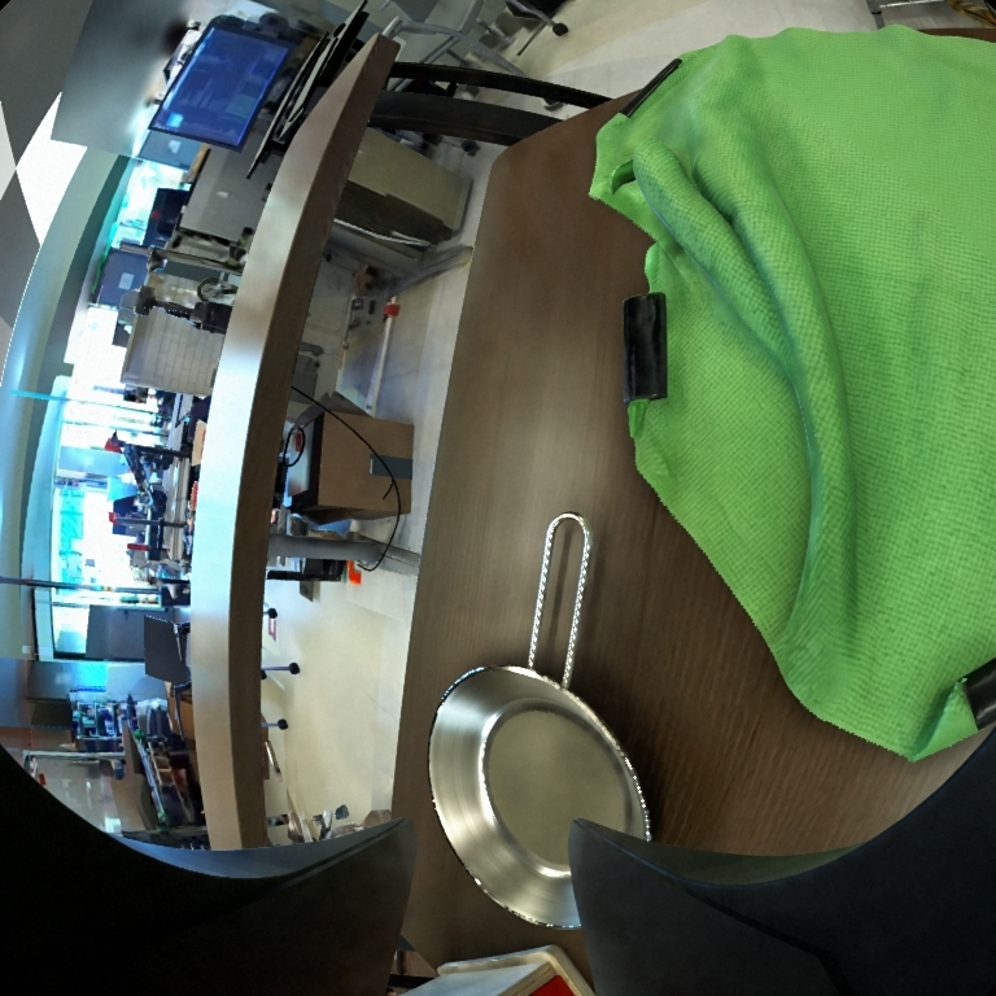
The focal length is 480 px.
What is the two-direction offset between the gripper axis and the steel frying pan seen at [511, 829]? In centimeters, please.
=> Shift 0.9 cm to the right and 12.3 cm down.
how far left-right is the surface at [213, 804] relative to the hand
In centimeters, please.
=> That's 19.2 cm to the left.
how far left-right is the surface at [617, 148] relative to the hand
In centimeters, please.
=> That's 6.7 cm to the right.
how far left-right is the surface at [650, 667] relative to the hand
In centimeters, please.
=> That's 6.2 cm to the right.
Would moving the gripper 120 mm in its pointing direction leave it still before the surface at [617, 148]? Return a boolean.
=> true
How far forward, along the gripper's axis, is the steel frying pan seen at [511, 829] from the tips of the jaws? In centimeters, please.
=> Approximately 10.0 cm.
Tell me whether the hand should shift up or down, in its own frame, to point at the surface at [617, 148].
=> In the gripper frame, pointing straight at the surface at [617, 148] requires the gripper to move up.
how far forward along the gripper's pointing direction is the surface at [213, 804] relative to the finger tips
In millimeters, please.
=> Still 117 mm.
